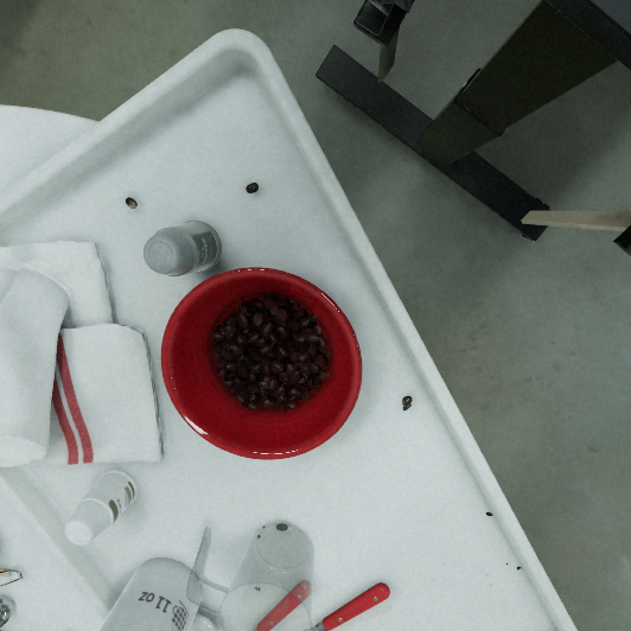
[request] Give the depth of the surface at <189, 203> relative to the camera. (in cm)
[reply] It's 37.2 centimeters away.
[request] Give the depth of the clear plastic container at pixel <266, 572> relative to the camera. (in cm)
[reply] The clear plastic container at pixel <266, 572> sits about 36.7 centimeters away.
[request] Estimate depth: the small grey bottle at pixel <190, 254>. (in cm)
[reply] 32.3 centimeters from the camera.
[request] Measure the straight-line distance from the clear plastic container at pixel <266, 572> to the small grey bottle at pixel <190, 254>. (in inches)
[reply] Approximately 10.8 inches.
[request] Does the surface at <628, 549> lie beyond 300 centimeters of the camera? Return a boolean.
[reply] false
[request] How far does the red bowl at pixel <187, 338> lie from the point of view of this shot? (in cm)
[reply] I'd say 36.0 centimeters.
